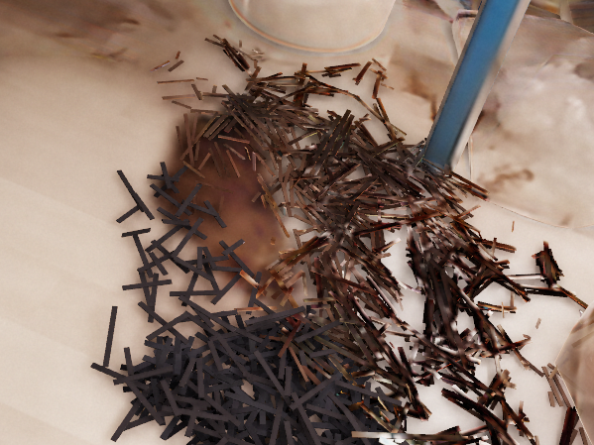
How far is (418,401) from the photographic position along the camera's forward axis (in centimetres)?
77.1

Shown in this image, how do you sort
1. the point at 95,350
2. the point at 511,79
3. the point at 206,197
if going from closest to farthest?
the point at 95,350, the point at 206,197, the point at 511,79

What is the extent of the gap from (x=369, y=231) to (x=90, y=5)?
0.424 meters

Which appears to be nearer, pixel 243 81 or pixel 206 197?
pixel 206 197

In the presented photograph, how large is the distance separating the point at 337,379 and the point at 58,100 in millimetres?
406

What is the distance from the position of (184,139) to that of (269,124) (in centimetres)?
8.6

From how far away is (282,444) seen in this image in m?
0.719

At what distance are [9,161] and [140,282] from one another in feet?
0.596

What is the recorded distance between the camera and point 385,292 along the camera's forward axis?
2.804ft

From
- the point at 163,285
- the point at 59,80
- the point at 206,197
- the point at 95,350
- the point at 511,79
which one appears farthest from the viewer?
the point at 511,79

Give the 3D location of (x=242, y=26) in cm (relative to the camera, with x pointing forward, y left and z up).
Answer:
(108.3, 6.2, 22.5)

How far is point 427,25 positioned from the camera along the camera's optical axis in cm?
116.0

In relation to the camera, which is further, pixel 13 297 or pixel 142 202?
pixel 142 202

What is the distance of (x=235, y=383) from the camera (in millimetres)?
747

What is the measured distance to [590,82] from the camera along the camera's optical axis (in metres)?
0.957

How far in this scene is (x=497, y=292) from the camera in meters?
0.882

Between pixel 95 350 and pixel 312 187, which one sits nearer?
pixel 95 350

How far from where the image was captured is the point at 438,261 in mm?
881

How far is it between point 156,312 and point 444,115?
1.120ft

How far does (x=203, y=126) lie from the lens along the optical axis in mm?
956

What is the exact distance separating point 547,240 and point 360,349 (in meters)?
0.260

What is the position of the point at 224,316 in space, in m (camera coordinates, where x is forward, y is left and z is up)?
(0.793, 0.060, -0.078)

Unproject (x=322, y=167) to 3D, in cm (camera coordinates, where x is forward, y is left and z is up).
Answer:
(93.5, -2.5, 5.4)
